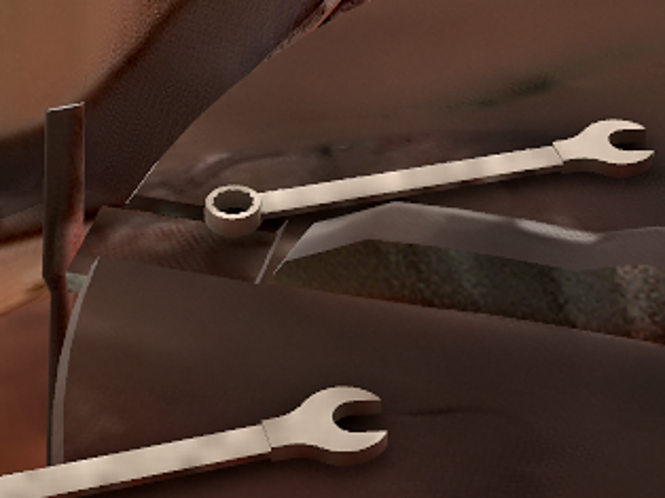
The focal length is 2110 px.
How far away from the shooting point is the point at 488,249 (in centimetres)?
68.3

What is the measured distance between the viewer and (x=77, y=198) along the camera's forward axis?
1.06m

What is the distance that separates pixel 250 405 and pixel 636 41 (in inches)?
9.80

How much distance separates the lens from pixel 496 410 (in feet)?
2.16

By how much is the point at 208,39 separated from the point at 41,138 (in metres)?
0.14

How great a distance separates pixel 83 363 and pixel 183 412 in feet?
0.13

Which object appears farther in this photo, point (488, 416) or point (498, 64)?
point (498, 64)

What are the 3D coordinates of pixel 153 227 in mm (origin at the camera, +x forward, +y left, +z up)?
(738, 63, 7)

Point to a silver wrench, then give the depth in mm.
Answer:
(26,488), 624 mm

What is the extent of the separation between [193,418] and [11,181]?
822 millimetres

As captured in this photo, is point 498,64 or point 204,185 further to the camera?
point 498,64

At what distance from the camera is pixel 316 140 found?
769 mm

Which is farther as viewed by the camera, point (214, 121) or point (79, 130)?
point (79, 130)

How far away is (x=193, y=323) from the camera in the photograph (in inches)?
27.19

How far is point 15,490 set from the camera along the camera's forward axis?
62.4cm

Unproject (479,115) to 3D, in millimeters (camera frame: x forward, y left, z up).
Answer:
(781, -54, 49)

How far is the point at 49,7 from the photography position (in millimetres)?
1380

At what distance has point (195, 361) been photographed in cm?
67.6
